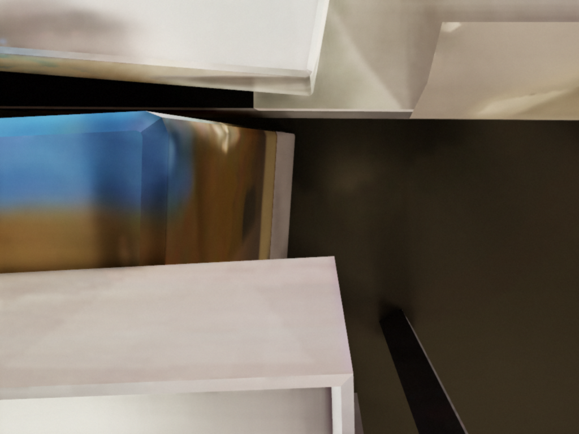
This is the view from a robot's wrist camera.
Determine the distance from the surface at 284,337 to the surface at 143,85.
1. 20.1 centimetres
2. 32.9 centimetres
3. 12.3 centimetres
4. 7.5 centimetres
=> 1.
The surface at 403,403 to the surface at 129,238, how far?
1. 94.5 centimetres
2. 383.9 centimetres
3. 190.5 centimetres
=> 1.
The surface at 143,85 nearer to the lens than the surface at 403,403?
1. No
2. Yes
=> 2.
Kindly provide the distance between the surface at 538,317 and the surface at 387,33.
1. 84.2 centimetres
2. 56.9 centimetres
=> 1.
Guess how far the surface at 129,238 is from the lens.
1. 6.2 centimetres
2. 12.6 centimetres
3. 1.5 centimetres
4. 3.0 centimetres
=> 2.
